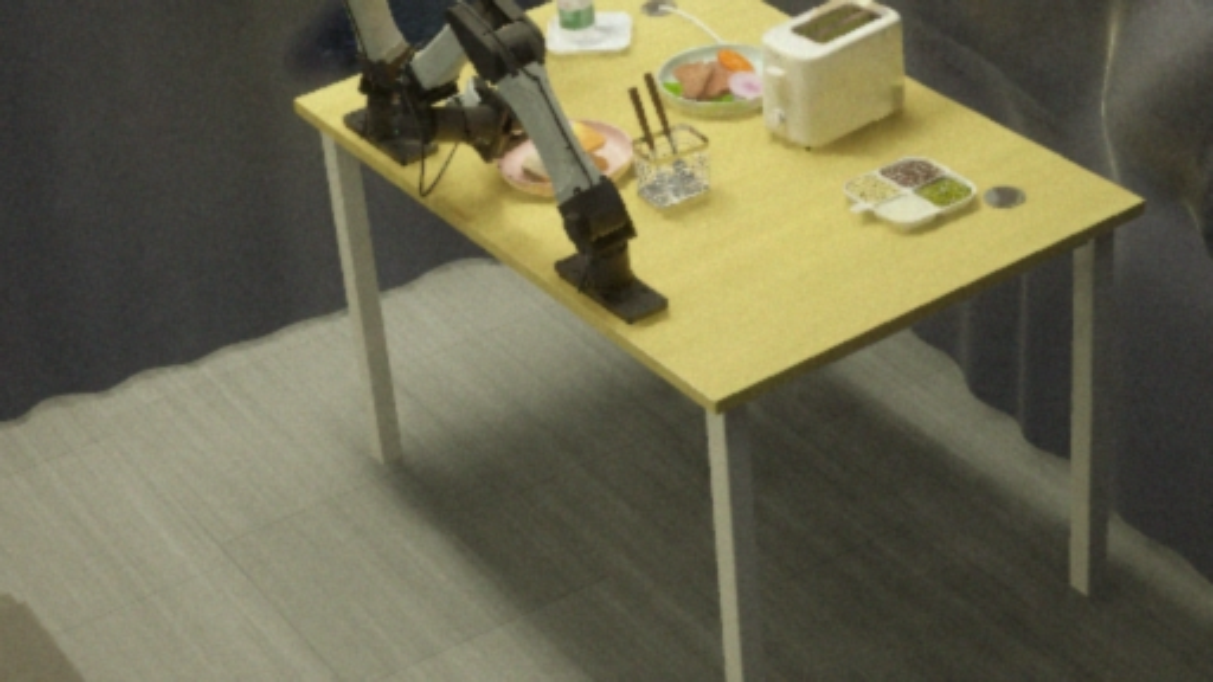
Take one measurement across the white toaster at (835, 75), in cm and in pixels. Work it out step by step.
Actual size ~ 22.8 cm
Opposite edges: (762, 75), (904, 75)
Size in pixels = 904 - 762 = 142 px
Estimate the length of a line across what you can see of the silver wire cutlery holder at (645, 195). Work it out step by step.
Actual size ~ 11.4 cm
Opposite edges: (635, 173), (708, 163)
Size in pixels = sqrt((708 - 635)**2 + (173 - 163)**2) = 74 px
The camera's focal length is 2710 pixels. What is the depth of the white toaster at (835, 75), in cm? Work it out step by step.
Distance from the camera = focal length * actual size / size in pixels = 2710 * 22.8 / 142 = 435.1 cm
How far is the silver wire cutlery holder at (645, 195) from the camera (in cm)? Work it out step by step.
Distance from the camera = focal length * actual size / size in pixels = 2710 * 11.4 / 74 = 417.5 cm
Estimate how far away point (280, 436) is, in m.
4.930
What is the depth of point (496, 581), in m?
4.519
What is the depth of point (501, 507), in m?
4.693
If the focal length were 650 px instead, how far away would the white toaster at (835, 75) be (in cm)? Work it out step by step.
Distance from the camera = focal length * actual size / size in pixels = 650 * 22.8 / 142 = 104.4 cm
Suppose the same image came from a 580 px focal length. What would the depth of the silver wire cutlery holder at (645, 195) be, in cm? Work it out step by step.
Distance from the camera = focal length * actual size / size in pixels = 580 * 11.4 / 74 = 89.4 cm
